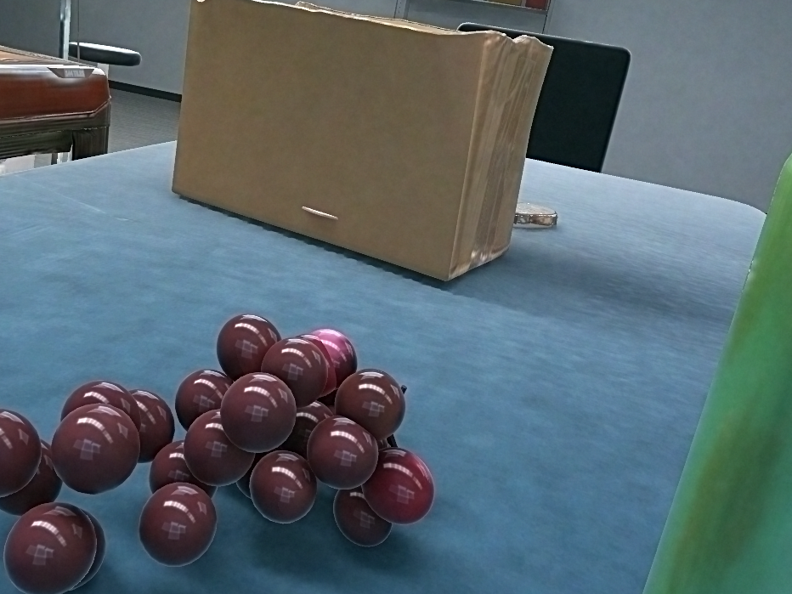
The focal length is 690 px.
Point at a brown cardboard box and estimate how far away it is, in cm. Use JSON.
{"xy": [367, 144], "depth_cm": 44.0}
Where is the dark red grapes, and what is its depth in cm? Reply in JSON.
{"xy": [320, 408], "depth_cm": 20.6}
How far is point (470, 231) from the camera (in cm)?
44.4
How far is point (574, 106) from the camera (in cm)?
174.6
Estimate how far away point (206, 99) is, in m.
0.508
